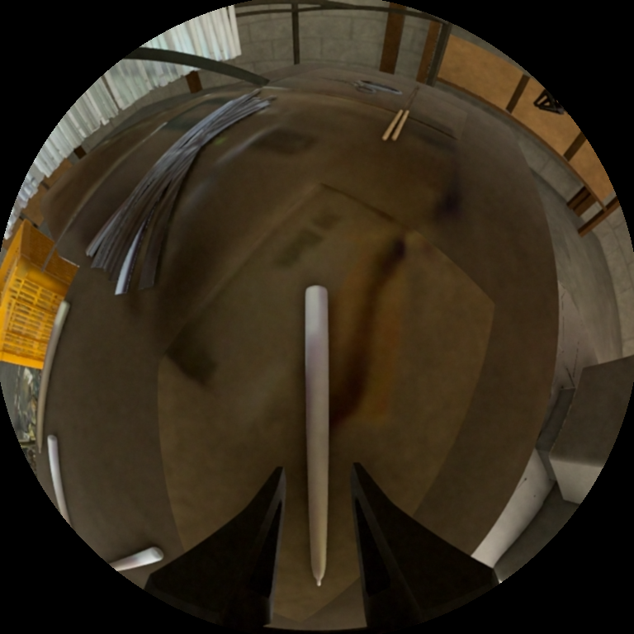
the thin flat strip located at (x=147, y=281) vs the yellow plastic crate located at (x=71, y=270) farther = The yellow plastic crate
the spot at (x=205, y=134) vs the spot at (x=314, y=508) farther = The spot at (x=205, y=134)
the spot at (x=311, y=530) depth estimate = 0.082 meters
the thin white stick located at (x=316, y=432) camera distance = 0.097 meters
